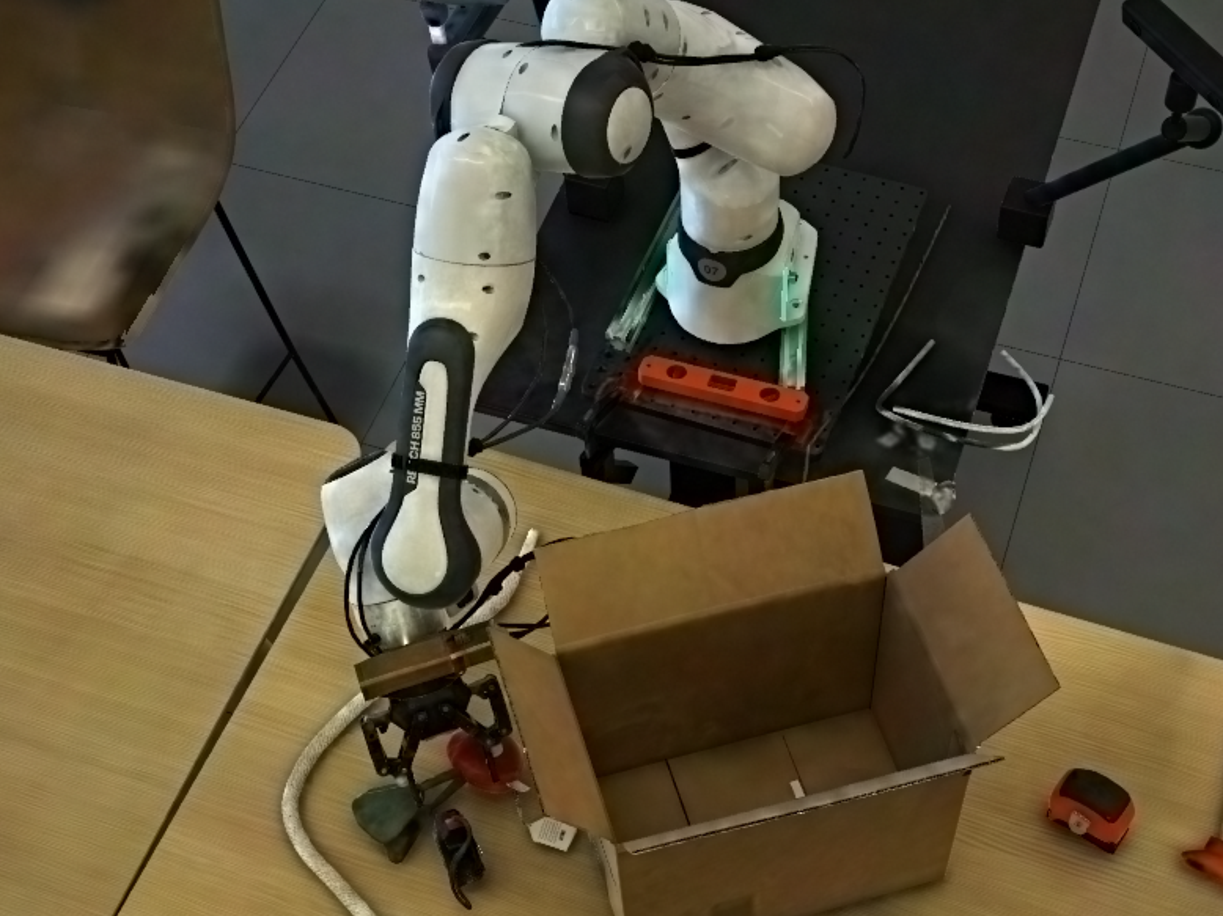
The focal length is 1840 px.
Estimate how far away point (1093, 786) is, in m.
1.82
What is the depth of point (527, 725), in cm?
158.3
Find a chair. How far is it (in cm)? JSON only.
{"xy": [124, 96], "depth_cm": 282.8}
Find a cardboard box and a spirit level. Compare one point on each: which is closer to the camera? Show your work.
Cardboard box: pixel (681, 660), depth ≈ 177.9 cm
Spirit level: pixel (750, 399), depth ≈ 212.5 cm
Comparison: 177.9 < 212.5
Closer: cardboard box
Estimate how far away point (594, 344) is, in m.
2.23
